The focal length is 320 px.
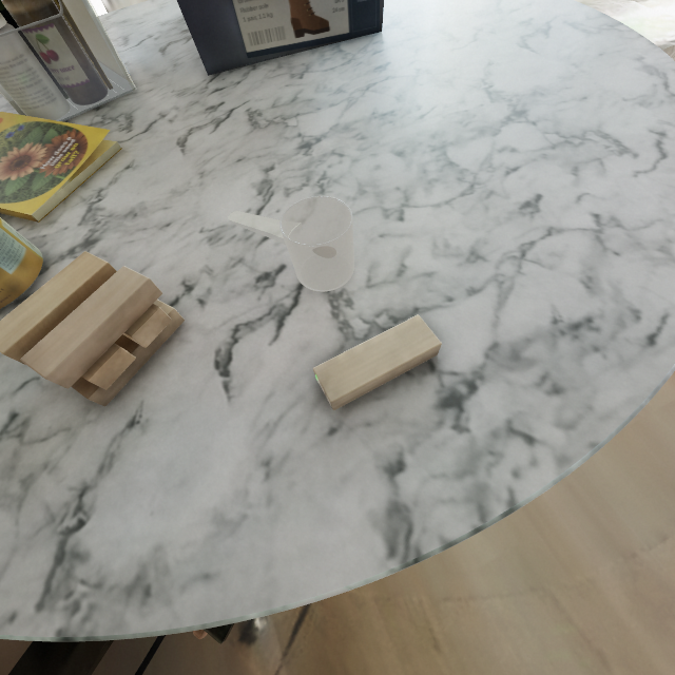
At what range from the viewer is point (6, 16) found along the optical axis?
1.202 ft

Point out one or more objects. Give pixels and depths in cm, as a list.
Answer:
- cloudy plastic scoop (311, 229): 24.0 cm
- yellow rectangular slab (45, 179): 33.0 cm
- wooden block (419, 347): 19.1 cm

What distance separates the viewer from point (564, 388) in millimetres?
187

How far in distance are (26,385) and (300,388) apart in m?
0.191

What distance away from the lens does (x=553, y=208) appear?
0.854ft

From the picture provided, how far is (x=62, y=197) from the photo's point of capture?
32.6 centimetres

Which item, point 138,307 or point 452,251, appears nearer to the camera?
point 138,307

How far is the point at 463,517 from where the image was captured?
0.160m

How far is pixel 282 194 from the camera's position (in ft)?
0.987

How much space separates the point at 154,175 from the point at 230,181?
88mm

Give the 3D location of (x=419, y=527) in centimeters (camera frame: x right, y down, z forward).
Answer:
(4.0, 9.4, 15.9)

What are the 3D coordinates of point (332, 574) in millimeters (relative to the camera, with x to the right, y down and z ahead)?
(-2, 113, 153)

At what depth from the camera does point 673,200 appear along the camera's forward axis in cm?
25.3

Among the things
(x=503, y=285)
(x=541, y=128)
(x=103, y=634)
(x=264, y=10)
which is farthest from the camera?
(x=264, y=10)

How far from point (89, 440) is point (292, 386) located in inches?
5.05

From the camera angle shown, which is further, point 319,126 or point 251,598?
point 319,126

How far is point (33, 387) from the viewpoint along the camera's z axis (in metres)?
0.220

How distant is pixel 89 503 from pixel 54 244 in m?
0.244
